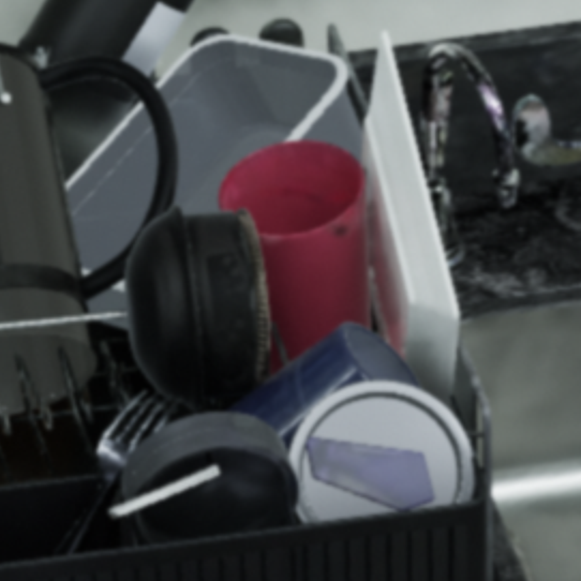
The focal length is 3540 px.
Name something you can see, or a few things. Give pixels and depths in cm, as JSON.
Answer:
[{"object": "fork", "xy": [112, 451], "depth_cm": 169.8}]

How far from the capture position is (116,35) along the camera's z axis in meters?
1.957

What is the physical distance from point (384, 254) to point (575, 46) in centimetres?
35.6

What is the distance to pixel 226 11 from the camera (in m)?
2.113

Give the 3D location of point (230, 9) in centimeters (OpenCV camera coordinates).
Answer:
(-3.6, -16.8, 211.3)

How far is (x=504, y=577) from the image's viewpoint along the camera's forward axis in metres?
1.884

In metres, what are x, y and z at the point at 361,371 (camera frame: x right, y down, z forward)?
(0.034, 0.040, 1.726)

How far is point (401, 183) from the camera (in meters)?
1.798

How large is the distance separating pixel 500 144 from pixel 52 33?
0.854ft

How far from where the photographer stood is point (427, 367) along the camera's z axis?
5.909 feet

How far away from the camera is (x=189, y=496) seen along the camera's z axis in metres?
1.682

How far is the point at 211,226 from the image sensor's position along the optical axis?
1779mm

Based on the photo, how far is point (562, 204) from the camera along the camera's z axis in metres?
2.186
